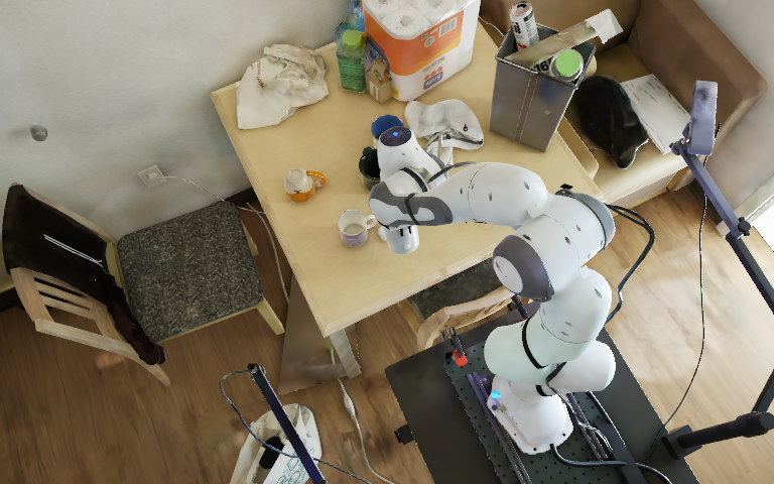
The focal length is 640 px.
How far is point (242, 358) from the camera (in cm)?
249.1
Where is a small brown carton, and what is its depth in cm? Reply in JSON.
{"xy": [381, 93], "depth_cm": 194.7}
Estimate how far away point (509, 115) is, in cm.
183.0
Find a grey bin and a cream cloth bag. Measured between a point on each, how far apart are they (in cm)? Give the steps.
Grey bin: at (512, 83), depth: about 169.3 cm
Cream cloth bag: at (297, 82), depth: about 195.3 cm
Gap in the image plane: about 60.8 cm
Depth gap = 195.3 - 169.3 = 26.0 cm
Distance = sqrt(gap in the image plane^2 + depth gap^2) = sqrt(60.8^2 + 26.0^2) = 66.1 cm
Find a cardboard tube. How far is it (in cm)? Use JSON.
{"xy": [537, 52], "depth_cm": 163.2}
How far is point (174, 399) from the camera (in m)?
2.437
